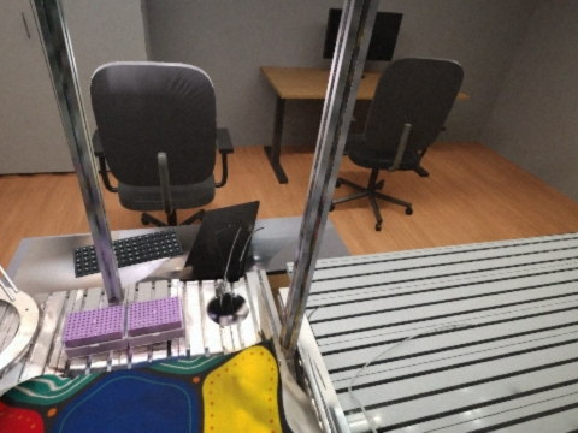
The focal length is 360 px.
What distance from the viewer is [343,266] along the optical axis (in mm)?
979

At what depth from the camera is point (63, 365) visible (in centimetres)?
73.4

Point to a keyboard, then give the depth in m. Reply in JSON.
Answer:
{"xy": [169, 245], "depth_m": 1.061}

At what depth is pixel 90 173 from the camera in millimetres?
666

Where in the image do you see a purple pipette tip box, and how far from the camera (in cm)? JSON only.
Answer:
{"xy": [151, 313], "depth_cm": 79.0}

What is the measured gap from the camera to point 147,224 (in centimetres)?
228.3

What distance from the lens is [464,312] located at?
2.919 feet

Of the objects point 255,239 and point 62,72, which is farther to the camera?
point 255,239

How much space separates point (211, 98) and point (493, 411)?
1303 mm

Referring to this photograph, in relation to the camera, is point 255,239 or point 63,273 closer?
point 63,273

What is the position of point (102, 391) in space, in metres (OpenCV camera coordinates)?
(-0.364, 0.343, 0.699)

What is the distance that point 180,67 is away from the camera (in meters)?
1.310

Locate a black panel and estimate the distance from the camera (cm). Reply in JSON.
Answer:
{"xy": [224, 241], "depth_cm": 105.6}

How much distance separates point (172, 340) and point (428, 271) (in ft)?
2.206

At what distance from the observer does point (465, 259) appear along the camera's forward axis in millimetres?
1045

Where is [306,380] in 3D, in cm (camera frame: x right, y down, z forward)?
(3.3, 31.9, 70.5)

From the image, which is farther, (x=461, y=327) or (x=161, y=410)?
(x=461, y=327)

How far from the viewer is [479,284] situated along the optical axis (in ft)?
3.161

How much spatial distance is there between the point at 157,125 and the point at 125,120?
0.116 meters

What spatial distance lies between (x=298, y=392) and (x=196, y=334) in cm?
26.9
